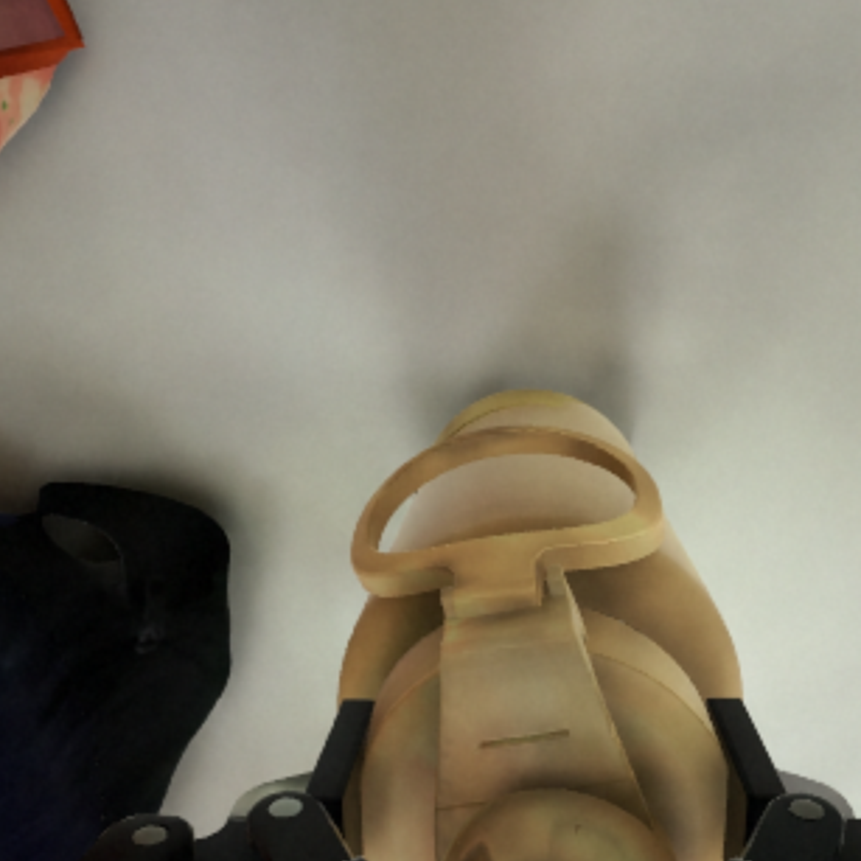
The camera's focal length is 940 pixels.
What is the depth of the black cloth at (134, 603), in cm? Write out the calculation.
Actual size ≈ 12.6 cm
Edges: (86, 482), (190, 740)
Size in pixels = √((190 - 86)² + (740 - 482)²) = 278 px
Depth = focal length × actual size / size in pixels = 940 × 12.6 / 278 = 42.6 cm
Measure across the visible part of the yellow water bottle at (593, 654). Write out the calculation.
Actual size ≈ 8.5 cm
Edges: (339, 674), (734, 644)
Size in pixels = √((734 - 339)² + (674 - 644)²) = 396 px
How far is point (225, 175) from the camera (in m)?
0.380
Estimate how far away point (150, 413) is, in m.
0.409
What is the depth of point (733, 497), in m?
0.425
